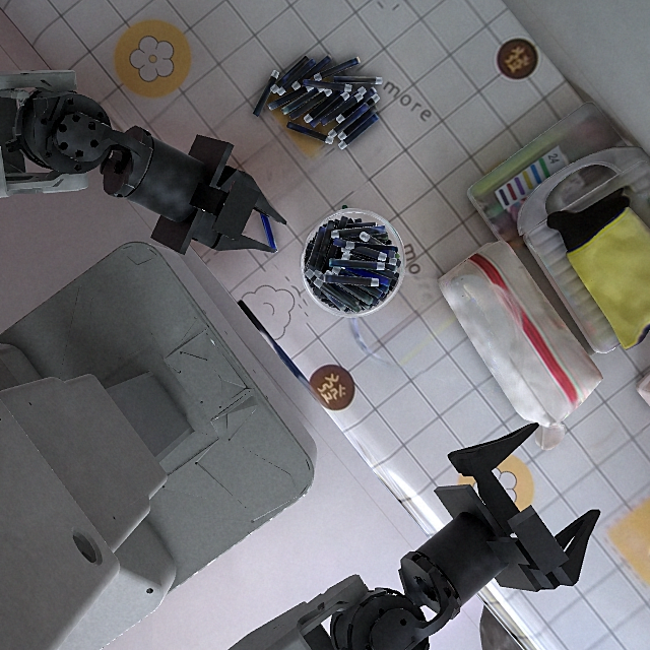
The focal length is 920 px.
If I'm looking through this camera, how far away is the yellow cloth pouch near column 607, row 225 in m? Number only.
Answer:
0.90
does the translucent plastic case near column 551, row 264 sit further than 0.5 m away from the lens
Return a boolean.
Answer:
true
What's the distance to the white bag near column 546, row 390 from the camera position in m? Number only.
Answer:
0.90
